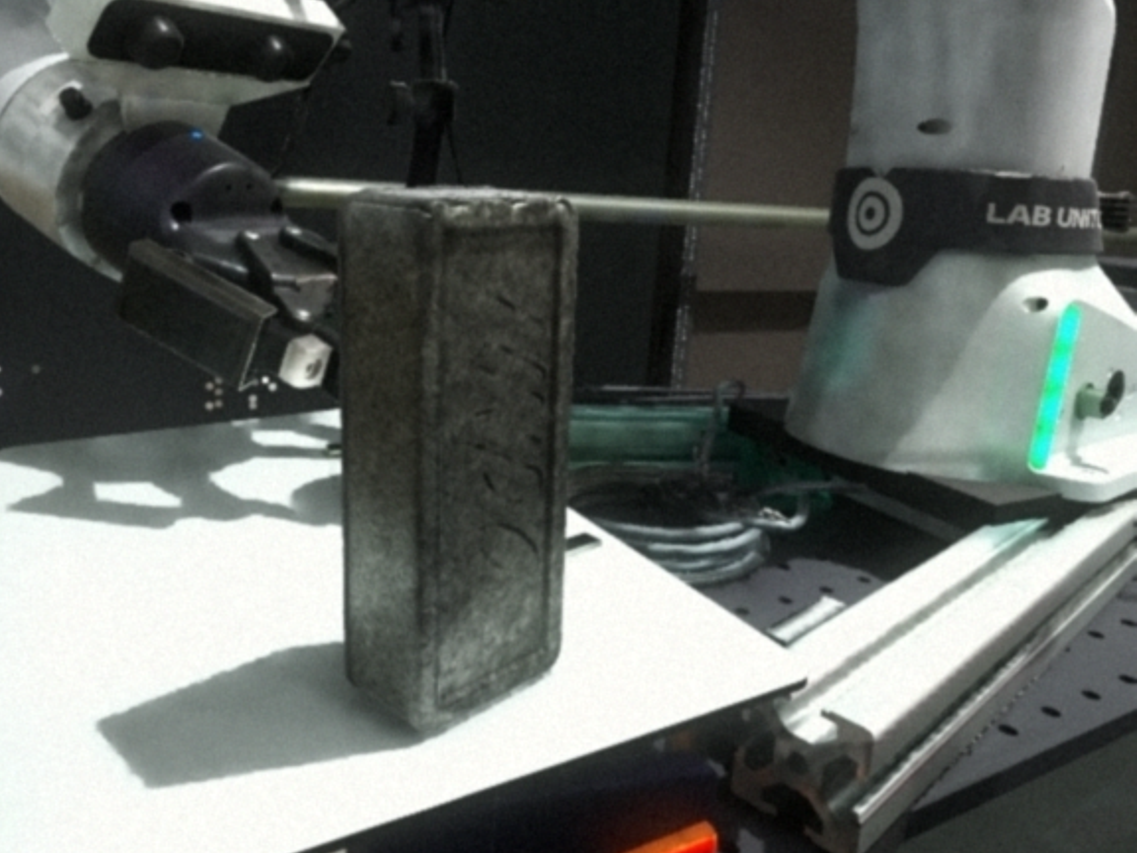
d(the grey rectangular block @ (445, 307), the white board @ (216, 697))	4.7 in.
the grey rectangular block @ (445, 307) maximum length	5.0 in.
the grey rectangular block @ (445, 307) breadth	2.3 in.
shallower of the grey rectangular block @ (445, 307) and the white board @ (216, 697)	The grey rectangular block.
